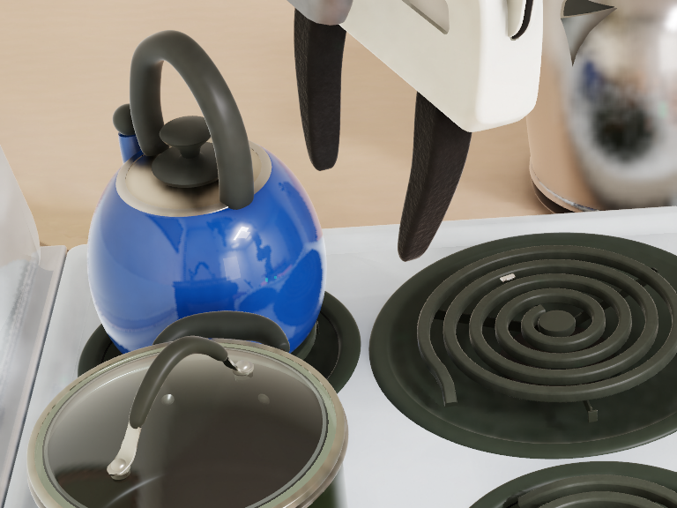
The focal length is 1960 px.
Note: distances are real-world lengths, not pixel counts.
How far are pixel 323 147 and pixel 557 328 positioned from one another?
32.5cm

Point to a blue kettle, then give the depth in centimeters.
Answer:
(207, 197), 123.1 centimeters

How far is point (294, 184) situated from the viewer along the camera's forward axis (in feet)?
4.165

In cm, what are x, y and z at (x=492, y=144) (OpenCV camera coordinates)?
(12.5, -8.9, 159.7)

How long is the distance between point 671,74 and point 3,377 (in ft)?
1.681

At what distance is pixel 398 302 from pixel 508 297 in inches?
3.11

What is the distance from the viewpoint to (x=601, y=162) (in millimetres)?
1436

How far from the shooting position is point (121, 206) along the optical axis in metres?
1.242

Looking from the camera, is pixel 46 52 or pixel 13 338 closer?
pixel 13 338

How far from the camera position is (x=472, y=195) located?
153.1 cm

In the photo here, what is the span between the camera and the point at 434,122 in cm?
91.3

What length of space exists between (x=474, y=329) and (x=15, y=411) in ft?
1.014

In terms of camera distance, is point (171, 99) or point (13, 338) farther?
point (171, 99)

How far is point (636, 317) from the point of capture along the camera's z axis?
4.449 feet

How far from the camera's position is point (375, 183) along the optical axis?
1554mm

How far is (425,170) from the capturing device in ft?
3.056

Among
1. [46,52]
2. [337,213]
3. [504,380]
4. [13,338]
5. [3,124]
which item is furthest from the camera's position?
[46,52]

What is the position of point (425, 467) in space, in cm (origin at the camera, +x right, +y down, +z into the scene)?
(5.4, 13.3, 122.3)
